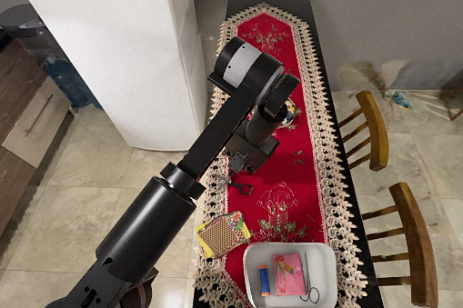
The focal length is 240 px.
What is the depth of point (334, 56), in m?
2.020
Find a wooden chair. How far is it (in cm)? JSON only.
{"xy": [379, 158], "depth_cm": 85.1}
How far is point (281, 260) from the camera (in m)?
0.531
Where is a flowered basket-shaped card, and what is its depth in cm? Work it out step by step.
Pixel: (232, 234)
Endpoints: (207, 244), (243, 222)
Apparent size = √((243 − 207)² + (244 − 222)²) = 42 px
True size ≈ 10.2 cm
Depth = focal length × true size / apparent size = 240 × 10.2 / 42 = 58.3 cm
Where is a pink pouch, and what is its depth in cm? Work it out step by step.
Pixel: (292, 277)
Endpoints: (274, 275), (302, 272)
Apparent size = √((302 − 274)² + (275 − 272)²) = 28 px
True size ≈ 6.1 cm
Depth = focal length × true size / apparent size = 240 × 6.1 / 28 = 52.3 cm
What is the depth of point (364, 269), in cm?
53.5
